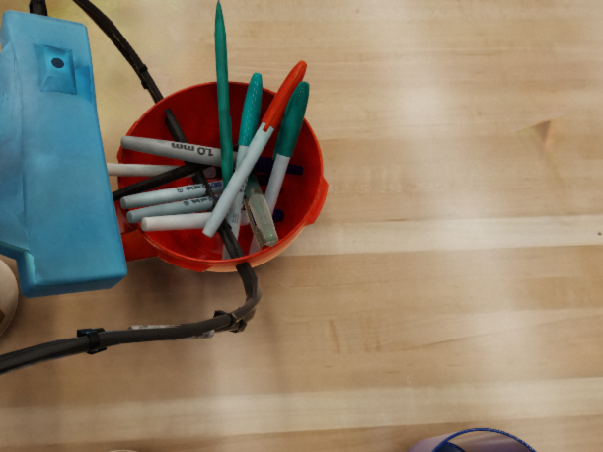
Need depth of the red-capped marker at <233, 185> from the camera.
It's about 35.1 cm away.
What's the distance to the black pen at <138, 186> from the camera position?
It's 33.7 cm away.
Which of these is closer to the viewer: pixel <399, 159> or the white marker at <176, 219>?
The white marker at <176, 219> is closer.
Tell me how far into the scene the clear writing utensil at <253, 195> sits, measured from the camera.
Roughly 35.8 cm.
